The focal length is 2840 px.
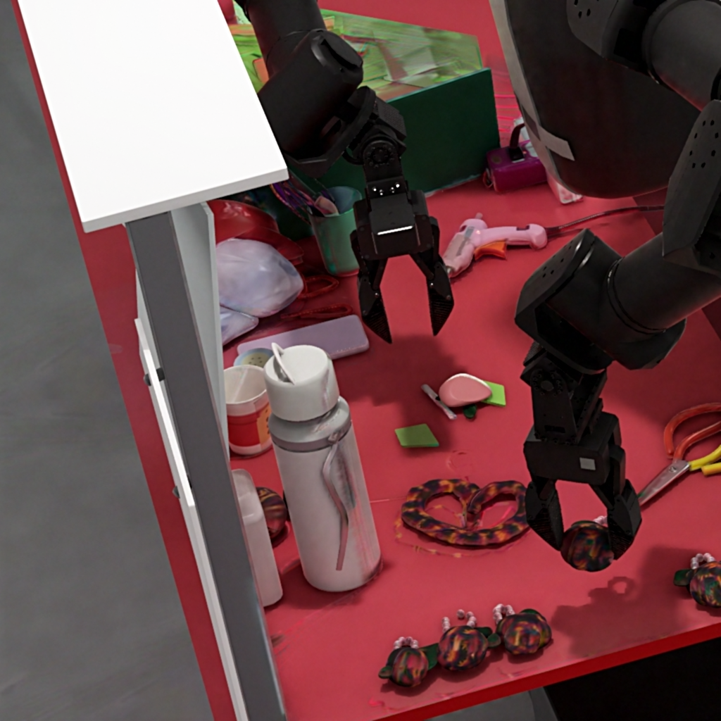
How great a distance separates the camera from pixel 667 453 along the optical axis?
3018 mm

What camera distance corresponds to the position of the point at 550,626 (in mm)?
2838

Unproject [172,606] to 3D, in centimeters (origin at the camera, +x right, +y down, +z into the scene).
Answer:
(-27.1, 35.5, 409.4)

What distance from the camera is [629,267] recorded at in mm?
2501

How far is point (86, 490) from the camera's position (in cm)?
435.6

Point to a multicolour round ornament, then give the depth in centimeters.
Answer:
(456, 652), 278.6 centimeters

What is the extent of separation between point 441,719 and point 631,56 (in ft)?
4.763

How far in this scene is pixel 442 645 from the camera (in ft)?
9.168

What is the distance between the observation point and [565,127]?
282.5 cm

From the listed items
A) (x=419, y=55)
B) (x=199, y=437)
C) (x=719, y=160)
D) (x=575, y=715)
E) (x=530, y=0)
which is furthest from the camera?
(x=419, y=55)

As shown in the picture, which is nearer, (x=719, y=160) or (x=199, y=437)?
(x=719, y=160)

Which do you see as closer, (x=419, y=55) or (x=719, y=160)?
(x=719, y=160)

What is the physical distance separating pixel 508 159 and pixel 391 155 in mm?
570

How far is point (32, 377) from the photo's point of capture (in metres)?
4.631

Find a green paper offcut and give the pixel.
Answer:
(414, 439)

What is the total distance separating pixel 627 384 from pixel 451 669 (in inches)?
19.48

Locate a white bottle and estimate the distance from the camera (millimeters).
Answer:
(322, 447), 2831 millimeters

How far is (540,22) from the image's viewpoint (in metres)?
2.748

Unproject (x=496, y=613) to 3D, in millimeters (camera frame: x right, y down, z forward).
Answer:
(137, 254, 2848)

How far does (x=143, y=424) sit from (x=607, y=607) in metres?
0.653

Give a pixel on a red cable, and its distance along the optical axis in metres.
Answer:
(632, 209), 3.401 metres
